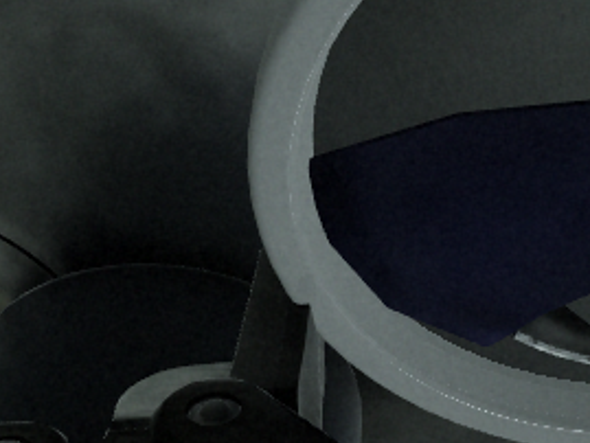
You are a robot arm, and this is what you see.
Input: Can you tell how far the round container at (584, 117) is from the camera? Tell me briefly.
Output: Around 5.0 in.
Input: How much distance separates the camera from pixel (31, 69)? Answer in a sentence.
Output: Pixel (31, 69) sits about 9.1 in away.
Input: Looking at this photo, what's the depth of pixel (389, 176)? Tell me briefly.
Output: 5.3 in or so.
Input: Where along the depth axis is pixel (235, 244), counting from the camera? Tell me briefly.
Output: Somewhere near 10.2 in.
